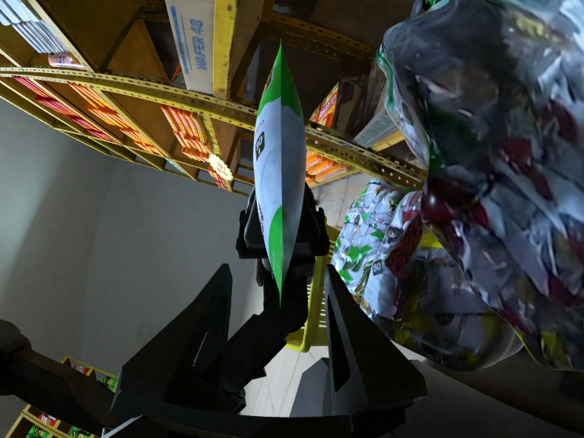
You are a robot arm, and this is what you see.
> I'm trying to figure out if the green white snack bag at (274, 214) or the yellow steel rack at (72, 72) is closer to the camera. Which?
the green white snack bag
> What is the distance between the camera and the spot at (134, 55)? Report lengths in millimeters.
627 mm
> the depth at the spot at (458, 332)? Report lengths in millimeters.
211 mm
